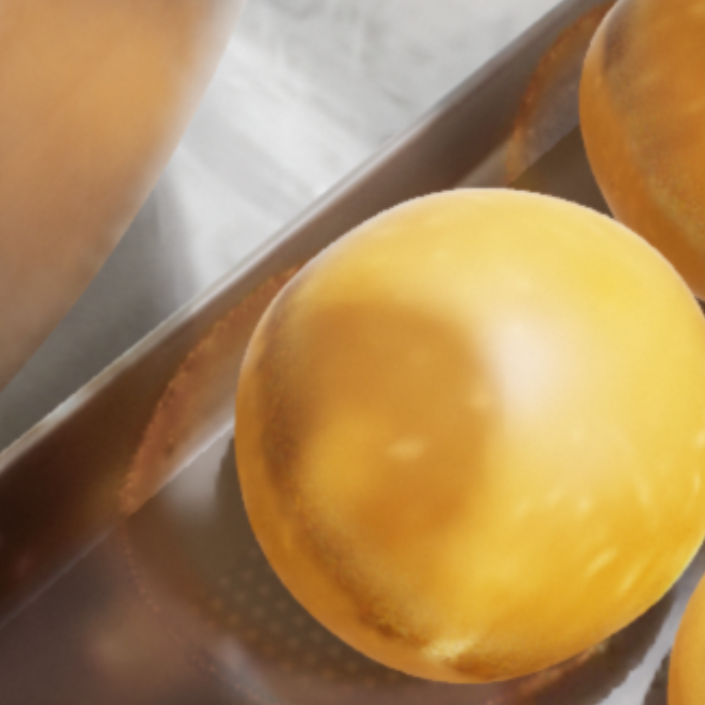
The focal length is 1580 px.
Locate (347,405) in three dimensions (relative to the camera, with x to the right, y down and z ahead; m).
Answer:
(-0.001, 0.009, 0.281)

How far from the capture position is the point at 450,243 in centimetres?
29.5

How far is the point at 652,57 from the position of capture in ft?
1.123

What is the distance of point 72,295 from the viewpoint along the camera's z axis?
0.214 m

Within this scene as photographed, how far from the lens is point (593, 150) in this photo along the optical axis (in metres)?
0.361

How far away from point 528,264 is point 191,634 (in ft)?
0.332

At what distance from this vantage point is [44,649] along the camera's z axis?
316 mm

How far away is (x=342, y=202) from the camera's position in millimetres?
353

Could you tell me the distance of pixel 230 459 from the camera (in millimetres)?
340

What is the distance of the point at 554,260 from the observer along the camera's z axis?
29.2 centimetres

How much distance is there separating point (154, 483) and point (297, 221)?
0.064 m

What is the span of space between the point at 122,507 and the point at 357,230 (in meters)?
0.077

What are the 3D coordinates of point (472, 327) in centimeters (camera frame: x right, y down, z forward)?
(2.1, -0.4, 28.1)

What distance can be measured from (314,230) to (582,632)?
0.112 metres
